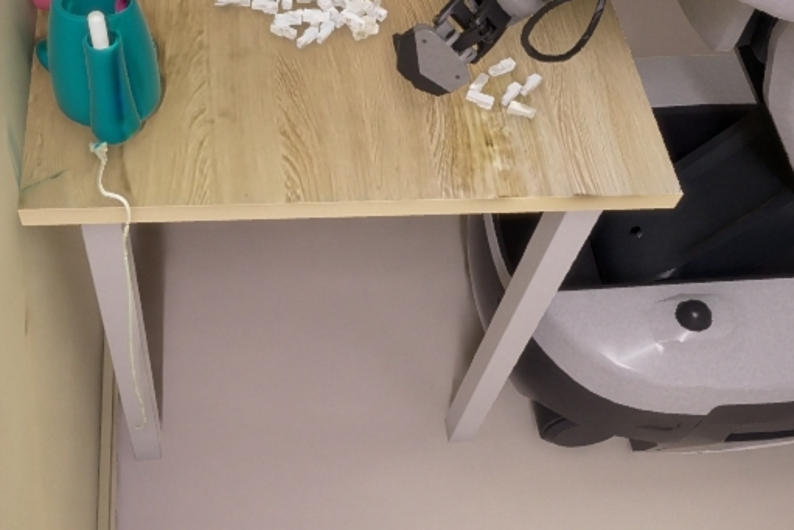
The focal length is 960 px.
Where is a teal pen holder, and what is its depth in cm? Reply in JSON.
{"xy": [95, 101], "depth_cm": 82.7}
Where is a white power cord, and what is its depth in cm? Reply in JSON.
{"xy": [97, 148], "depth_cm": 84.6}
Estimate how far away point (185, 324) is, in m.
1.584
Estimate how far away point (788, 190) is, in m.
1.304
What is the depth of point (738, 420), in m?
1.320
